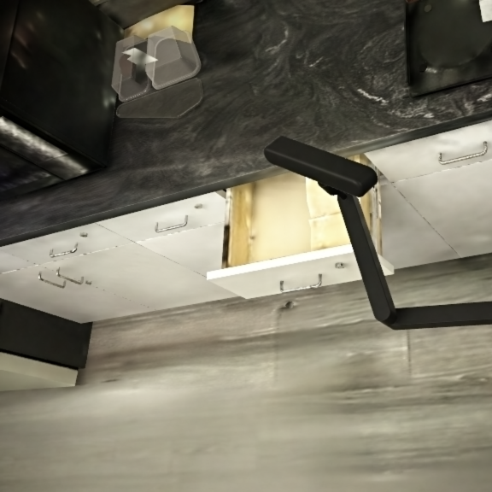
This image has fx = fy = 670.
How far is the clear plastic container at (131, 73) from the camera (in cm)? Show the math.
Real size ≈ 24.2 cm
Edges: (112, 74), (194, 44)
Apparent size = √((194 - 112)² + (74 - 44)²) = 87 px
Depth = focal length × real size / apparent size = 670 × 24.2 / 87 = 186.4 cm
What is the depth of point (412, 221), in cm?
180.2
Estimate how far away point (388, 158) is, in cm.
148.7
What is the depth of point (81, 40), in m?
1.773
